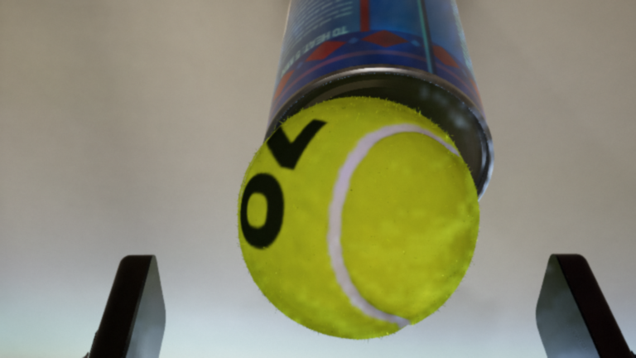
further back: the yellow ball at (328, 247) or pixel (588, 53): pixel (588, 53)
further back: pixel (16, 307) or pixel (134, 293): pixel (16, 307)
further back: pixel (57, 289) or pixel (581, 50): pixel (57, 289)
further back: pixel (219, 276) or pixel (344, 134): pixel (219, 276)
